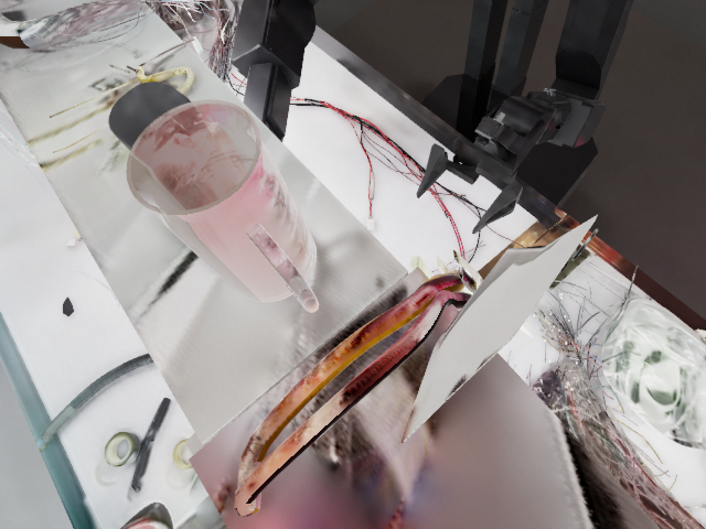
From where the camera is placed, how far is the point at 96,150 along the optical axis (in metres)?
0.512

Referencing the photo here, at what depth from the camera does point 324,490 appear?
0.336 m

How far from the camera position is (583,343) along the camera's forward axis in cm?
69.7

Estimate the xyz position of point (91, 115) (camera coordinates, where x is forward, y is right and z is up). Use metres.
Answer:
(0.536, -0.327, 0.186)

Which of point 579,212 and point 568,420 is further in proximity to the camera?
point 579,212

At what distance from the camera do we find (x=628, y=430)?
25.23 inches

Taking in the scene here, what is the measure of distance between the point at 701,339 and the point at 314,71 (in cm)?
91.0

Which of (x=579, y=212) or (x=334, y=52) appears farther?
(x=579, y=212)

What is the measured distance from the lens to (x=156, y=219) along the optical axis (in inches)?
18.12

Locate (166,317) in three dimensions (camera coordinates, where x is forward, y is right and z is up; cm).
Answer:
(41.3, -18.0, -5.1)

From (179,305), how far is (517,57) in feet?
3.156

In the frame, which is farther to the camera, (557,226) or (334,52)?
(334,52)

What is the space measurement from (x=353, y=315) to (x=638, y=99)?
6.335ft

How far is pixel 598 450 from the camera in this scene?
1.996ft

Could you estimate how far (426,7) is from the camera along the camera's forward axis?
212.6cm

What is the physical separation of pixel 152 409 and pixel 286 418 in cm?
51.3

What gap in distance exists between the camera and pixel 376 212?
84.3 centimetres

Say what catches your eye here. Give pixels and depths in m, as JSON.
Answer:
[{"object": "jug", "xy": [214, 212], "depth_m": 0.258}, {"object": "olive ring", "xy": [111, 442], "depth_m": 0.715}, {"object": "dark grey tube", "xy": [73, 407], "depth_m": 0.747}]
